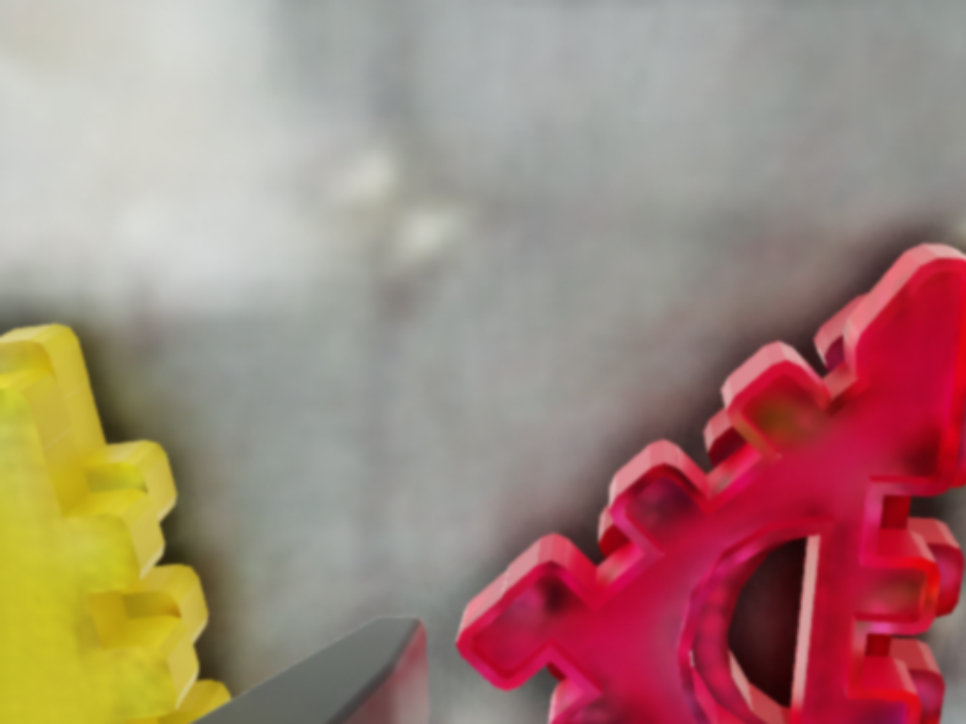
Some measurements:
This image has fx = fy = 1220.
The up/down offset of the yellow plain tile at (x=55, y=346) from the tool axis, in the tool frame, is 2.7 cm up.
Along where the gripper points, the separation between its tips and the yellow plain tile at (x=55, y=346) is 1.3 cm.
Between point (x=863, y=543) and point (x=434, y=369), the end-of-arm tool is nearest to point (x=863, y=543).
